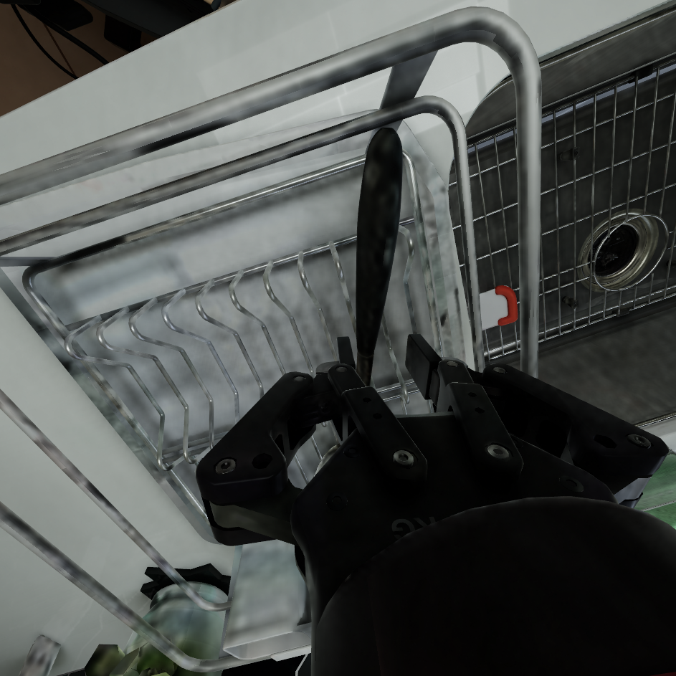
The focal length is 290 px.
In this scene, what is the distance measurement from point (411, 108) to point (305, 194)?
0.348 feet

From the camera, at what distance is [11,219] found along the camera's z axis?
0.218 m

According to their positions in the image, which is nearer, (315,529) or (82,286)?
(315,529)

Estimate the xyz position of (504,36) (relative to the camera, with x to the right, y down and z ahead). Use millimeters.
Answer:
(54, -96, 98)

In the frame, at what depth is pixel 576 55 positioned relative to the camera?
0.743 ft

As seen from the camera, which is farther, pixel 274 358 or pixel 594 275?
pixel 594 275

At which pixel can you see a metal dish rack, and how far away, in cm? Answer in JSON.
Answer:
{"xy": [434, 36], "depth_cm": 9.6}

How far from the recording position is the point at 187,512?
0.346 m

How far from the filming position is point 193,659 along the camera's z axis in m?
0.256

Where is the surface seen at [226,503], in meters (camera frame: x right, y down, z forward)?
(-0.030, 0.044, 0.077)

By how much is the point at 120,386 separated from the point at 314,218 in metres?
0.238

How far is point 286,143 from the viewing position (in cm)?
14.0

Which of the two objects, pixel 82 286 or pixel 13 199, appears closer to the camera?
pixel 13 199

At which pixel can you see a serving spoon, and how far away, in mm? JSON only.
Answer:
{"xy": [371, 293], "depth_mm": 178}

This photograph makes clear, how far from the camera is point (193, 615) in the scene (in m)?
0.354

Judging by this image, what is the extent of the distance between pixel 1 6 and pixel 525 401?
4.942 ft

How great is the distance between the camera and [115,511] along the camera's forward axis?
22.9 centimetres

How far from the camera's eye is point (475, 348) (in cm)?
18.9

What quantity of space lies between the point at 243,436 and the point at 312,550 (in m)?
0.039
